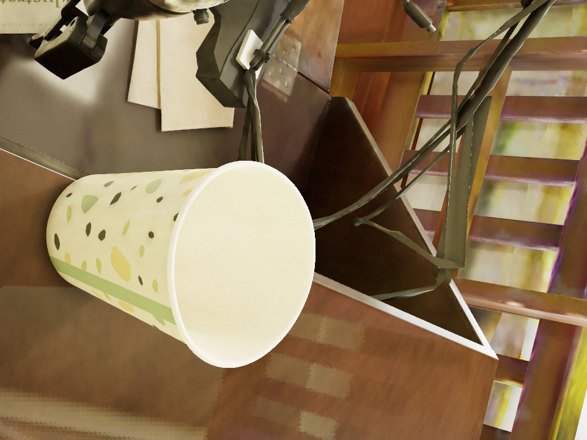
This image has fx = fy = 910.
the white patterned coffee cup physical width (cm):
8
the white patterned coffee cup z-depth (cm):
46
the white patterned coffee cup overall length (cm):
12
